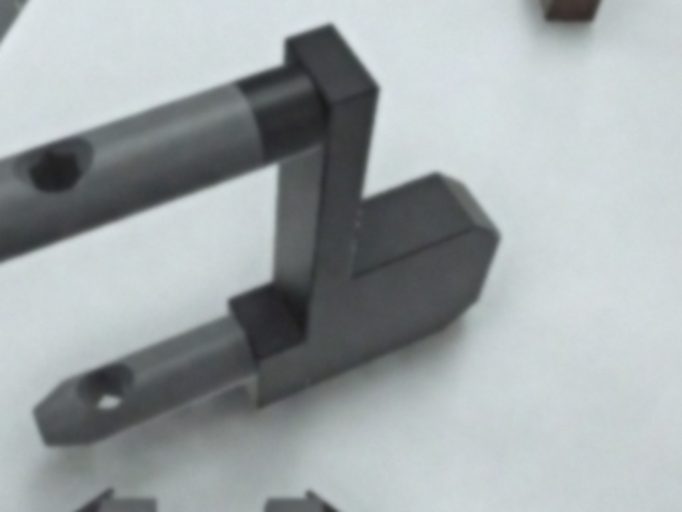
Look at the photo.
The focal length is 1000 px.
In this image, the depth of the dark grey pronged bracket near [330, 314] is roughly 13 cm.
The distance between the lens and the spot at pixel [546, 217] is 16 cm.
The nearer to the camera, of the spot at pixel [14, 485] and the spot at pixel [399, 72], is the spot at pixel [14, 485].
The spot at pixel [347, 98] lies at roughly 9 cm from the camera.
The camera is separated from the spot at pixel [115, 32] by 18 cm.
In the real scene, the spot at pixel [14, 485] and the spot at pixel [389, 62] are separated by 10 cm, point to point.
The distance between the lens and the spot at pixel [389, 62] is 18 cm.
